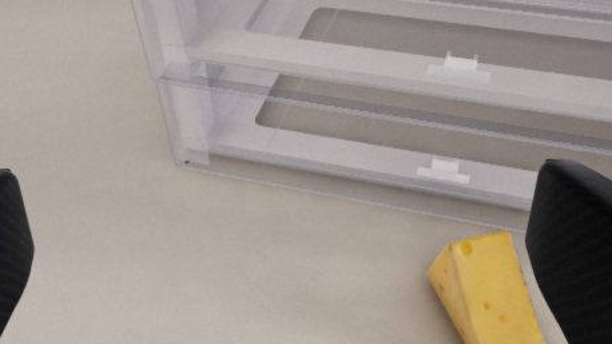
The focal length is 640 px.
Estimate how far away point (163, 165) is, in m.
0.423
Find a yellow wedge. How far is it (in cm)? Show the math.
Pixel: (479, 301)
Opposite edges: (453, 321), (530, 296)
Apparent size = √((530 - 453)² + (321 - 296)²) = 81 px
Real size ≈ 4.0 cm
Depth = focal length × real size / apparent size = 640 × 4.0 / 81 = 31.6 cm
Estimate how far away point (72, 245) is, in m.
0.376
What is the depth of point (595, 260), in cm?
10.4
